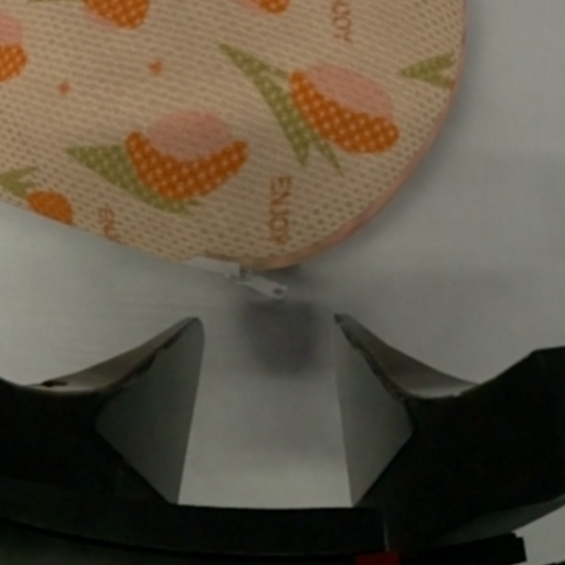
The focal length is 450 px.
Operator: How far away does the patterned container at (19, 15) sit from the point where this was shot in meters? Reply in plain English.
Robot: Looking through the camera, the patterned container at (19, 15) is about 0.109 m away.
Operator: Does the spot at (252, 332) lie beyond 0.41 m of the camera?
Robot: no
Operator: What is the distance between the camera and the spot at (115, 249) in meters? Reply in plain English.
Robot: In this image, the depth of the spot at (115, 249) is roughly 0.169 m.
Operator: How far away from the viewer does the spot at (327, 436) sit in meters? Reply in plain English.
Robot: The spot at (327, 436) sits 0.182 m from the camera.
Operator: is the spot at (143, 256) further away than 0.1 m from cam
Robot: yes
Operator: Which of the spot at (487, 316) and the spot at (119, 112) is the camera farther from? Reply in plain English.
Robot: Comparing the spot at (119, 112) and the spot at (487, 316), the more distant object is the spot at (487, 316).
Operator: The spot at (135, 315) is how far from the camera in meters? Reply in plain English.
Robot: The depth of the spot at (135, 315) is 0.173 m.
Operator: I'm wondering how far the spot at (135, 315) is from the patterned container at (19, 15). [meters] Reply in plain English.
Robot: A straight line from the patterned container at (19, 15) to the spot at (135, 315) would be 0.120 m long.
